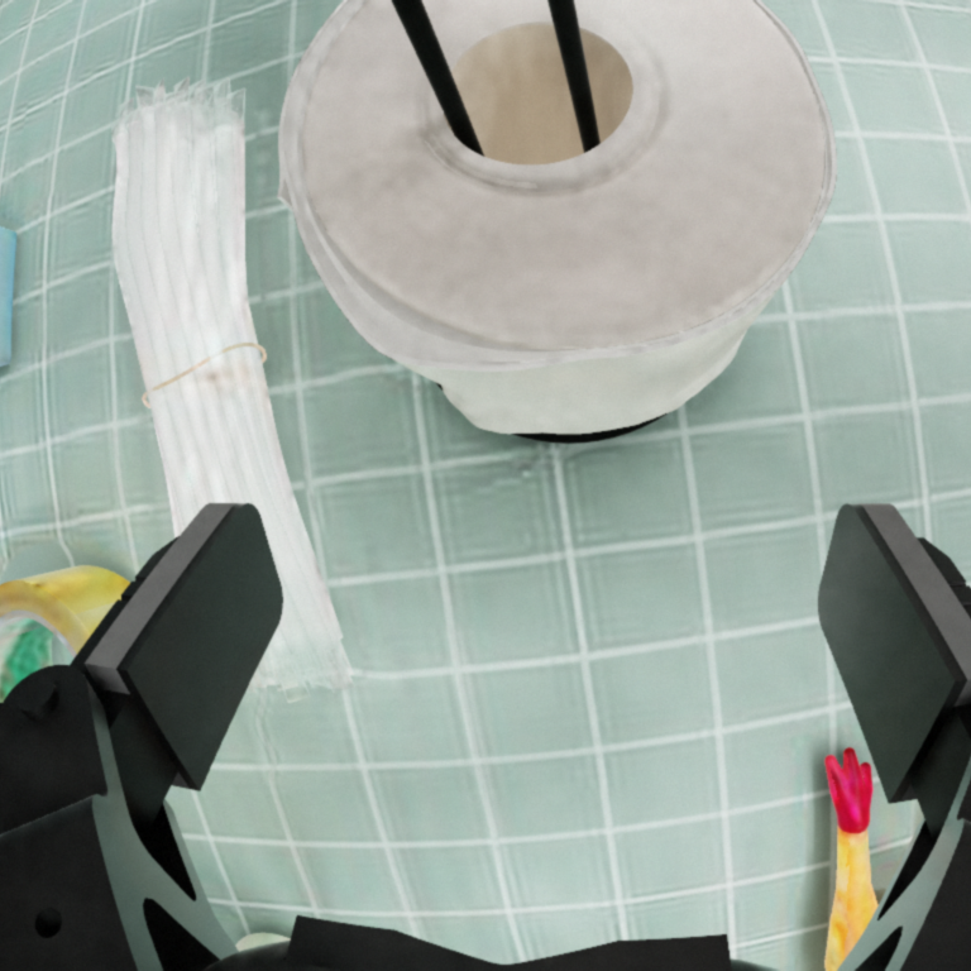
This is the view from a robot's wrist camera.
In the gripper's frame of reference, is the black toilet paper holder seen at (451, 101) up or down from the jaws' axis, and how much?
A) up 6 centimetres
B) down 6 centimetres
A)
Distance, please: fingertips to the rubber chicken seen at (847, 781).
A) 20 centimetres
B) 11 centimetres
A)
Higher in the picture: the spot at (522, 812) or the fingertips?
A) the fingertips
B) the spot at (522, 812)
A)
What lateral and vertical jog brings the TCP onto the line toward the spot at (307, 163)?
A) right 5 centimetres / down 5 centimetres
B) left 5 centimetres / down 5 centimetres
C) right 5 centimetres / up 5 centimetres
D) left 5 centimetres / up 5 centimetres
D)
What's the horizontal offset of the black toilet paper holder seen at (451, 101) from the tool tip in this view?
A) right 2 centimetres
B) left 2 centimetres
B)
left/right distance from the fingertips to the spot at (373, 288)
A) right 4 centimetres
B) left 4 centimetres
B)
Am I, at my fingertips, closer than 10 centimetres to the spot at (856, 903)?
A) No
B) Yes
A)
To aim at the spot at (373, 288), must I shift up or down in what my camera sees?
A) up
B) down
A)
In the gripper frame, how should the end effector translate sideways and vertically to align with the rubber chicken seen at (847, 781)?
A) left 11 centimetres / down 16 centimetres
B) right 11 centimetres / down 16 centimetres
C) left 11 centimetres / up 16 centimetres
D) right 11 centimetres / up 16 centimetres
B)
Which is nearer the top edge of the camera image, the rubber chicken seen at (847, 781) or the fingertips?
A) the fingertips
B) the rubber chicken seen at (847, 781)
A)
